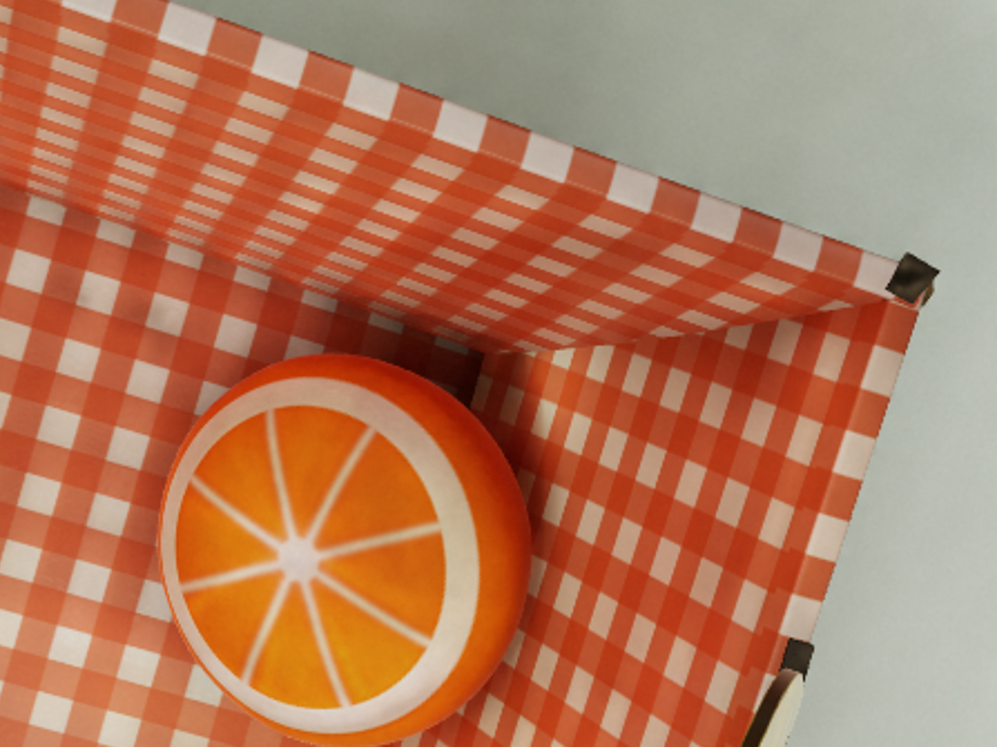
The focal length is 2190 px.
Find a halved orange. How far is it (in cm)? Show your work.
Pixel: (369, 527)
Endpoints: (205, 410), (481, 686)
Size in pixels = sqrt((481 - 205)^2 + (686 - 410)^2) = 390 px
Physical size: about 5.6 cm
Distance = focal length * physical size / size in pixels = 2190 * 5.6 / 390 = 31.4 cm
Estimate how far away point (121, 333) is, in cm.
32.9
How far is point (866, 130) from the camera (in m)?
0.35
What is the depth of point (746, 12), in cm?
34.7
